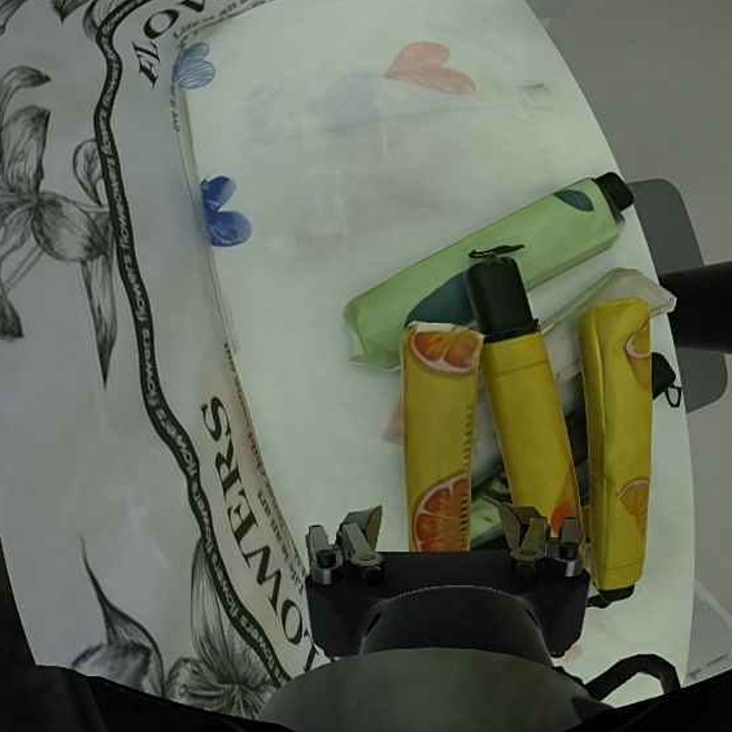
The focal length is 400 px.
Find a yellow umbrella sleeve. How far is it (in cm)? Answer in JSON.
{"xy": [441, 479], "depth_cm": 25.7}
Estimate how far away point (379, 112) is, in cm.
29.7
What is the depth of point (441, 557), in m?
0.14
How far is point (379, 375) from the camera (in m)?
0.34
